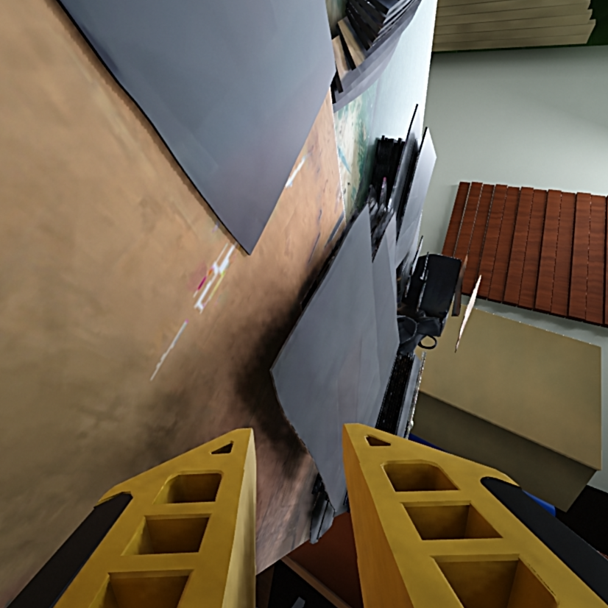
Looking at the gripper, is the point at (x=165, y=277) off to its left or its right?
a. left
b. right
a
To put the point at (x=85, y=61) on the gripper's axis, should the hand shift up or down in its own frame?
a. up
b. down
a
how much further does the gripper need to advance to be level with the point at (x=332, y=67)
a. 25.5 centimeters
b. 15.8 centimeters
b
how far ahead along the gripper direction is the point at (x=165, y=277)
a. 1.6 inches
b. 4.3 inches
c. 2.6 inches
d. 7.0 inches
a
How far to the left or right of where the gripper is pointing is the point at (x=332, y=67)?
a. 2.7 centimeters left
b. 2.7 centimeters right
b
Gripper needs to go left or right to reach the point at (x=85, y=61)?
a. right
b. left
b
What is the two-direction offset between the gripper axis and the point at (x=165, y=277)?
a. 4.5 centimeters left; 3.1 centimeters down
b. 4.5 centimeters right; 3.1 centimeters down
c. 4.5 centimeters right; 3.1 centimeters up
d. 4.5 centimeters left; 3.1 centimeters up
d
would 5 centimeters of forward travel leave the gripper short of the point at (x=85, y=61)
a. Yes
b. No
b
